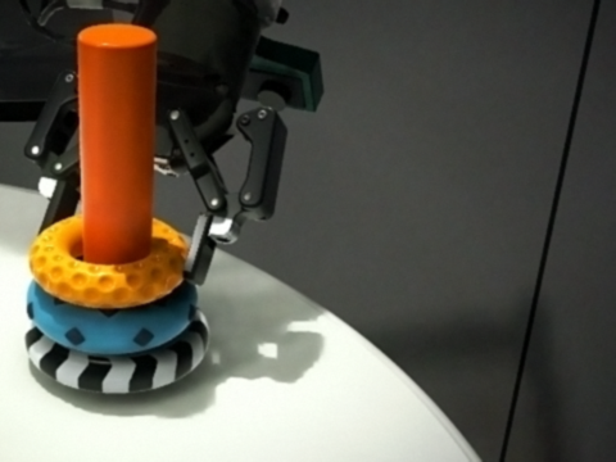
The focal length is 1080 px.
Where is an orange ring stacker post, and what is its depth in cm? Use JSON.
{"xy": [108, 236], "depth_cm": 58.1}
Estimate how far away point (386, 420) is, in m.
0.59
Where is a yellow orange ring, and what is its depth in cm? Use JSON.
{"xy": [159, 276], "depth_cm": 57.7}
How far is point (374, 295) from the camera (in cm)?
210.2
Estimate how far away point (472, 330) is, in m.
1.97
